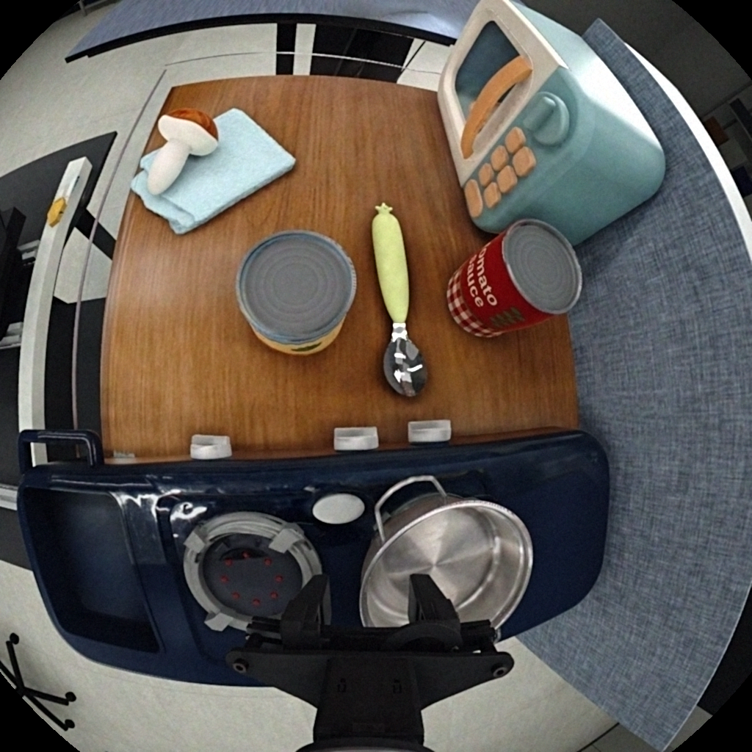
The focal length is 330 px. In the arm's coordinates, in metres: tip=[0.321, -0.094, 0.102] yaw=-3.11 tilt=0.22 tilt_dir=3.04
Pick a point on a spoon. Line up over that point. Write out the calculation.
Spoon: at (394, 285)
Where the gripper would land: (364, 577)
Error right in the picture: about 0.031 m
Error up in the picture: about 0.183 m
Picture right, in the arm's axes = (cos(yaw), sin(yaw)) = (cos(-3.11), sin(-3.11)) = (-1.000, -0.032)
Picture up, in the arm's axes = (-sin(yaw), cos(yaw)) = (0.032, -1.000)
Move = error right * picture right + error up * picture up = 0.031 * (-1.000, -0.032) + 0.183 * (0.032, -1.000) = (-0.025, -0.184) m
New position = tip + move = (0.321, -0.094) + (-0.025, -0.184) = (0.296, -0.278) m
Distance to move = sqrt((-0.025)^2 + (-0.184)^2) = 0.186 m
Lined up already (within 0.02 m)? 0.186 >= 0.02, so no
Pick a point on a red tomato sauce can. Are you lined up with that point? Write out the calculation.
Red tomato sauce can: at (534, 250)
Where the gripper would land: (364, 577)
Error right in the picture: about 0.106 m
Error up in the picture: about 0.193 m
Picture right, in the arm's axes = (cos(yaw), sin(yaw)) = (cos(-3.11), sin(-3.11)) = (-1.000, -0.032)
Picture up, in the arm's axes = (-sin(yaw), cos(yaw)) = (0.032, -1.000)
Move = error right * picture right + error up * picture up = 0.106 * (-1.000, -0.032) + 0.193 * (0.032, -1.000) = (-0.100, -0.196) m
New position = tip + move = (0.321, -0.094) + (-0.100, -0.196) = (0.221, -0.290) m
Distance to move = sqrt((-0.100)^2 + (-0.196)^2) = 0.220 m
Lined up (within 0.02 m)? 0.220 >= 0.02, so no
